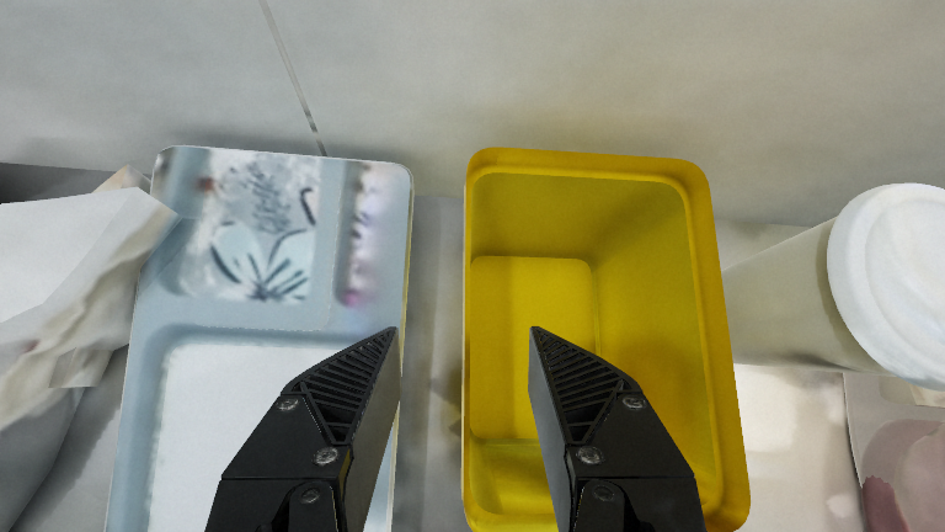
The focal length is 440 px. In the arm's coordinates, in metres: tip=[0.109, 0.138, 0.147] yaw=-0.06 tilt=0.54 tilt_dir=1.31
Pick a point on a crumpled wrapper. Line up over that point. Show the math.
Crumpled wrapper: at (79, 363)
Going straight down, the gripper lands at: (445, 362)
Error right in the image ≈ -0.191 m
Error up in the image ≈ -0.002 m
Image right, in the arm's axes = (cos(yaw), sin(yaw)) = (cos(-0.06), sin(-0.06)) = (0.998, -0.060)
Image up, in the arm's axes = (-sin(yaw), cos(yaw)) = (0.060, 0.998)
Move = error right × image right + error up × image up = -0.191 × (0.998, -0.060) + (-0.002) × (0.060, 0.998) = (-0.191, 0.009) m
Target = tip + move = (0.109, 0.138) + (-0.191, 0.009) = (-0.082, 0.147) m
Length of the move = √((-0.191)² + 0.009²) = 0.191 m
Lined up to begin with (within 0.02 m)? 0.191 ≥ 0.02, so no
